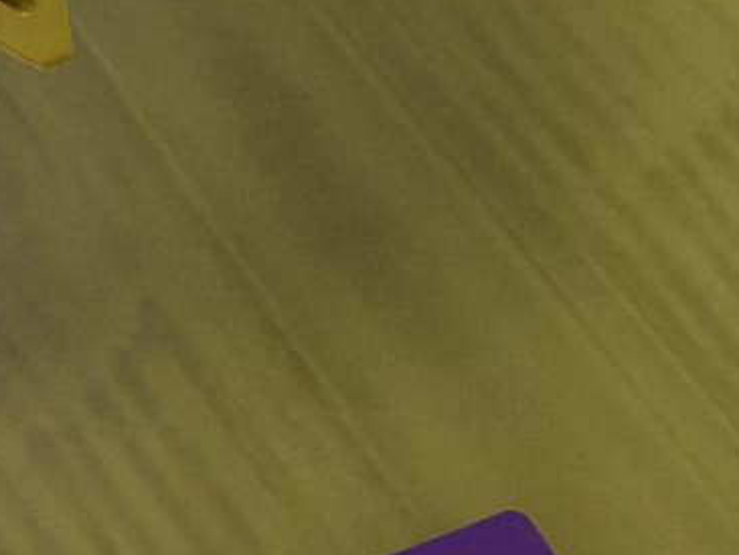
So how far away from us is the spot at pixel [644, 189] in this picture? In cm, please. 62.2 cm
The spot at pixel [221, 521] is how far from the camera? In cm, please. 58.1 cm
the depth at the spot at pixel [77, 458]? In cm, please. 58.6 cm
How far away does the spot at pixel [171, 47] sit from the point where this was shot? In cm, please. 63.4 cm
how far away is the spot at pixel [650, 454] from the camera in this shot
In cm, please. 59.2 cm
